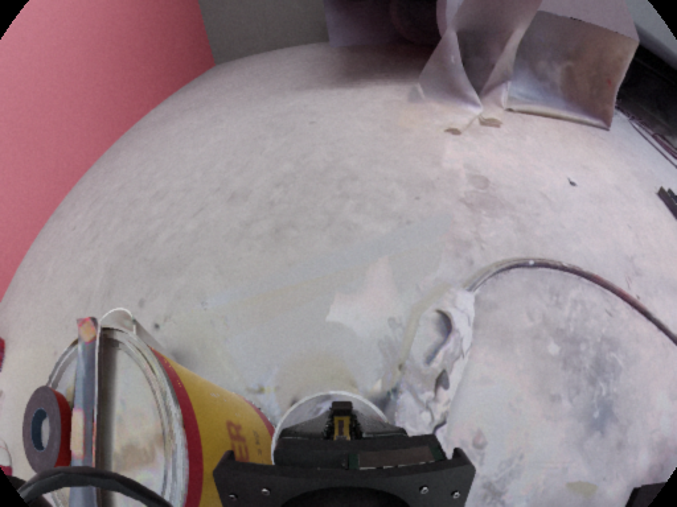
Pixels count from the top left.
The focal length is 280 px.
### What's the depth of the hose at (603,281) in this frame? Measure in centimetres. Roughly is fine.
31

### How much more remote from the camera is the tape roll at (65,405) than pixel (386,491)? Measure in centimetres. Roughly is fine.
3

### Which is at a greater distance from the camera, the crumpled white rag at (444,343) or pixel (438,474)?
crumpled white rag at (444,343)

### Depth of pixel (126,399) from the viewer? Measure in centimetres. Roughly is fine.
12

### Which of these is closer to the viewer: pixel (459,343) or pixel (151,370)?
pixel (151,370)

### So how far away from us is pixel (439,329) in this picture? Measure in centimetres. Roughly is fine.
28

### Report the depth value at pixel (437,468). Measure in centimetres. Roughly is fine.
8

